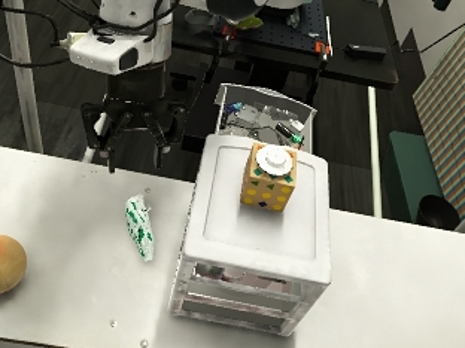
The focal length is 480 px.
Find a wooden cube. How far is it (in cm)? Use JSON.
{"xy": [266, 192], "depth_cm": 59.0}
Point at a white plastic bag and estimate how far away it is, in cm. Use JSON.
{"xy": [140, 228], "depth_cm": 72.2}
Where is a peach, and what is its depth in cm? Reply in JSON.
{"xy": [2, 255], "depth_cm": 60.5}
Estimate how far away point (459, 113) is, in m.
1.822
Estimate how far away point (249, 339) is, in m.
0.671
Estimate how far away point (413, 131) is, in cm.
236.1
